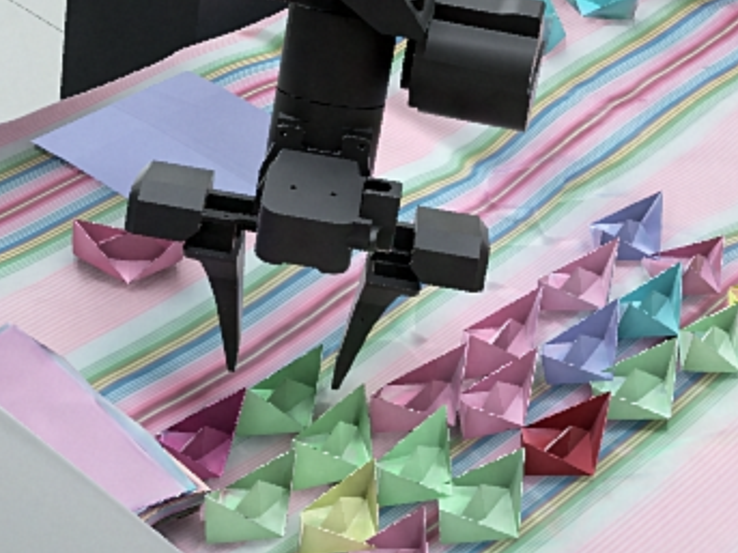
what depth is the green paper boat at x=276, y=394 at
1094 mm
Quick one: depth of the lavender paper boat at x=569, y=353?
1141 mm
please estimate depth for point x=435, y=108
1031 mm
Need the farther of point x=244, y=128 and point x=474, y=67 from the camera.
point x=244, y=128
How far back from the lens is point x=455, y=373?
1130 mm
Is the separation between point x=607, y=551 and the camera under 500 mm? Return a boolean.
false
